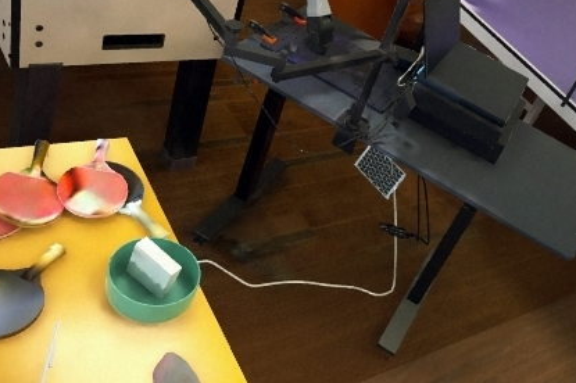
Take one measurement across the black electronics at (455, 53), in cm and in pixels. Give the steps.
Real span ≈ 42.8 cm
Edges: (423, 3), (502, 127)
Span in pixels = √((502 − 423)² + (127 − 3)²) = 147 px
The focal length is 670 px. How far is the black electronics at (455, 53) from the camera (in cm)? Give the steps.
Depth = focal length × real span / span in pixels = 670 × 42.8 / 147 = 195.1 cm
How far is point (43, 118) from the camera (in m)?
2.227
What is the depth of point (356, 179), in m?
3.094
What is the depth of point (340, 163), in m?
3.148
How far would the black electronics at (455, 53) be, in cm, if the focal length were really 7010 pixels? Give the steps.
Depth = focal length × real span / span in pixels = 7010 × 42.8 / 147 = 2041.0 cm
